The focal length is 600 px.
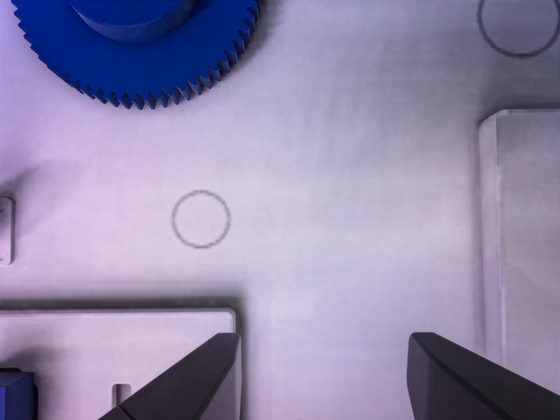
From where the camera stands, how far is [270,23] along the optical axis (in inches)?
6.35

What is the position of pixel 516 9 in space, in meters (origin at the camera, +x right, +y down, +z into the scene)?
(0.064, -0.054, 0.162)

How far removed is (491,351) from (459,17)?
0.09 metres

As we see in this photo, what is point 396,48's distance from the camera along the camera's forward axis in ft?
0.53

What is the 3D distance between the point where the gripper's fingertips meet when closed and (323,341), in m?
0.05

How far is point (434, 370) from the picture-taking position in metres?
0.09

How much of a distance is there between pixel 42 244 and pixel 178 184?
0.126ft

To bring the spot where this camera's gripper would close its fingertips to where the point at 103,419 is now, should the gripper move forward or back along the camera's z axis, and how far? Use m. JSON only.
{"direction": "back", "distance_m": 0.039}

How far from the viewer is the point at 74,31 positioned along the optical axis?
15.0cm

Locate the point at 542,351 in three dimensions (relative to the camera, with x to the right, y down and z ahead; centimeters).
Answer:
(6.2, 3.3, 14.3)

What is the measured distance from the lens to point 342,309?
0.16 m

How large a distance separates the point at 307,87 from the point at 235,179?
3.1cm

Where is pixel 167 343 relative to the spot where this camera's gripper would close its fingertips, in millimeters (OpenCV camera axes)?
(-35, 5, 40)

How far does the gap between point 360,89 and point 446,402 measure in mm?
95

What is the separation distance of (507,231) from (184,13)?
94mm

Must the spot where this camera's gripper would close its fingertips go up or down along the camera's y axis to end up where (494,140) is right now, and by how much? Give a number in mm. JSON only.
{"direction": "up", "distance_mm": 44}

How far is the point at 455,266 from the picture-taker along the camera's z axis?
15.8 cm

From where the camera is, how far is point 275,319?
157 mm

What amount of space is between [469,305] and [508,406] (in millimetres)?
88

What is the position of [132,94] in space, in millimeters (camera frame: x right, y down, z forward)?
(-37, -28, 149)

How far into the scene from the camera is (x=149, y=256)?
15.7 cm

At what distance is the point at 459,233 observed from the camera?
0.520ft
